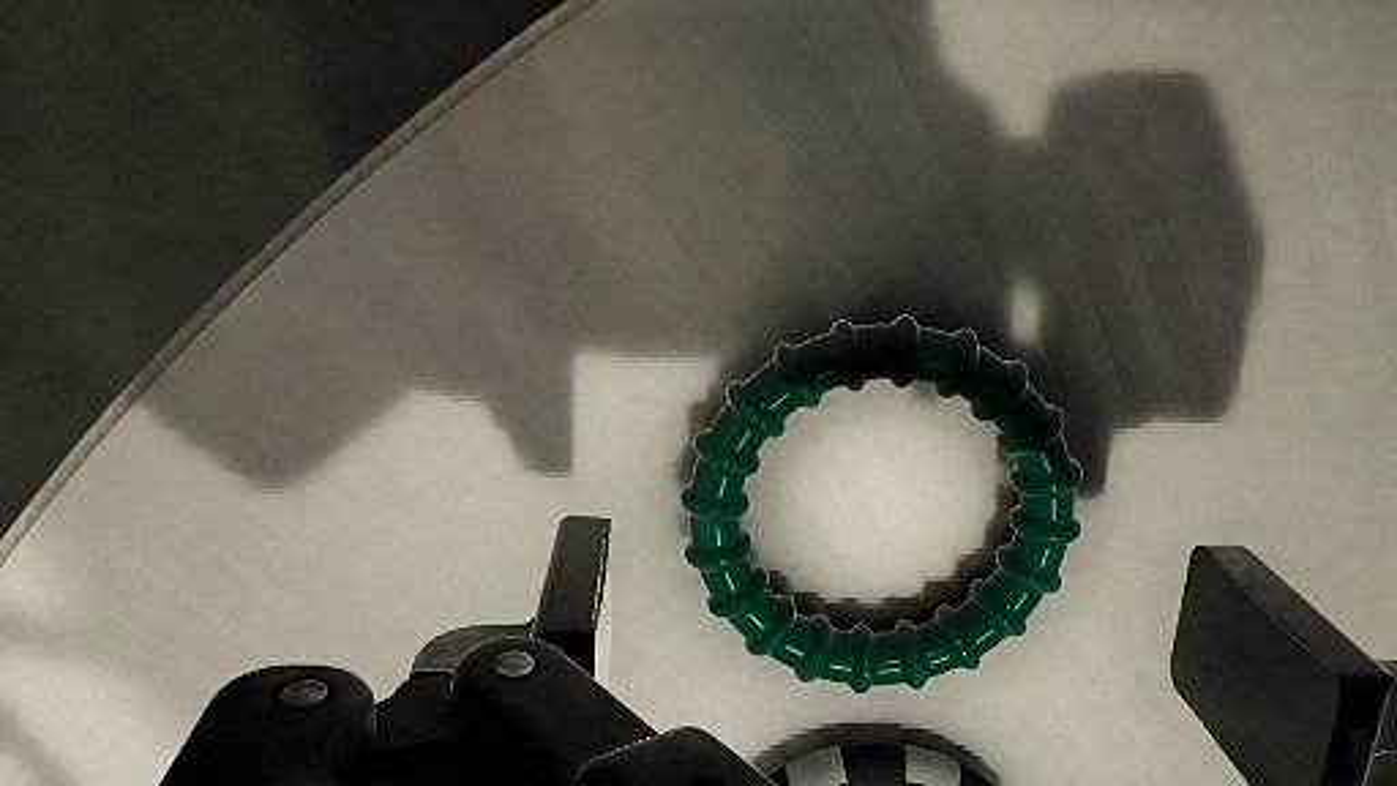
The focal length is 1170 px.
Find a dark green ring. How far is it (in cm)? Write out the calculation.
Pixel: (768, 626)
Edges: (687, 520), (1074, 488)
Apparent size = √((1074 − 687)² + (520 − 488)²) = 388 px
True size ≈ 6.0 cm
Distance from the camera = focal length × true size / apparent size = 1170 × 6.0 / 388 = 18.1 cm
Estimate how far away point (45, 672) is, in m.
0.20
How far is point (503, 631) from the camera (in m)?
0.13
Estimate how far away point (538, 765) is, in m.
0.10
